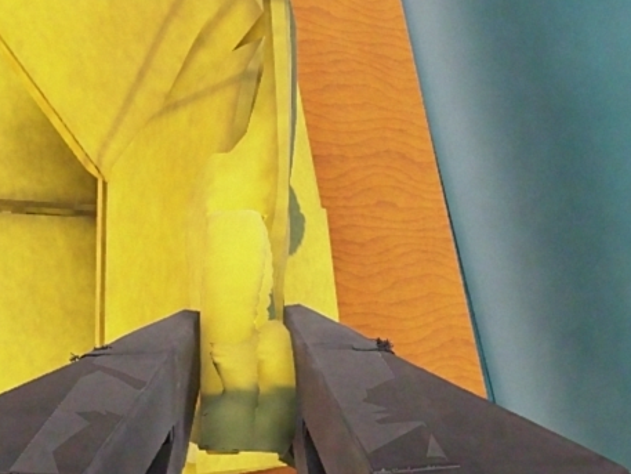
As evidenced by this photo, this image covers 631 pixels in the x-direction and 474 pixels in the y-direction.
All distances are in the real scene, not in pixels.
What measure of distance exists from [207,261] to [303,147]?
0.209 meters

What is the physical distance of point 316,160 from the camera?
391 millimetres

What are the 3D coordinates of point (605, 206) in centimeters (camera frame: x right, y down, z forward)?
(16.5, -1.7, 58.8)

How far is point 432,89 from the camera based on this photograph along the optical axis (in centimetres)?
62.7

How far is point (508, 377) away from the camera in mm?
607

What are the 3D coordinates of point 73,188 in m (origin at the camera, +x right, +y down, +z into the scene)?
(-0.070, -0.014, 0.299)

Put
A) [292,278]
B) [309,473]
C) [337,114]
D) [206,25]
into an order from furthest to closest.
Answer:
[337,114] > [292,278] > [206,25] > [309,473]

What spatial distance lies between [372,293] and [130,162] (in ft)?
0.657

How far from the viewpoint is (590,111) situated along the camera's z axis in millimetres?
591

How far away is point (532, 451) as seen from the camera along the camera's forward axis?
0.099m

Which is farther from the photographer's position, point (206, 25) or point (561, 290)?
point (561, 290)

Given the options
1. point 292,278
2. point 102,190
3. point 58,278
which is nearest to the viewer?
point 102,190

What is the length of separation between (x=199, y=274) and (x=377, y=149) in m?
0.248

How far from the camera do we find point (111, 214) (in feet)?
0.698

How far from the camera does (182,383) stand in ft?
0.481

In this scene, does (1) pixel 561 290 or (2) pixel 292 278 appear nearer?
(2) pixel 292 278

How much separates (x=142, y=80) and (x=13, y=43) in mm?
39

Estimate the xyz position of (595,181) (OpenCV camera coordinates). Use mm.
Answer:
(160, -32, 591)

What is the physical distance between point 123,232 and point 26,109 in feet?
0.339

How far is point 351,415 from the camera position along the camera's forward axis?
109 millimetres

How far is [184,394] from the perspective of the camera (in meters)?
0.149

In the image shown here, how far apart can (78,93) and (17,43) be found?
0.020 meters

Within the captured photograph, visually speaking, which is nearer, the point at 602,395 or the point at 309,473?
the point at 309,473
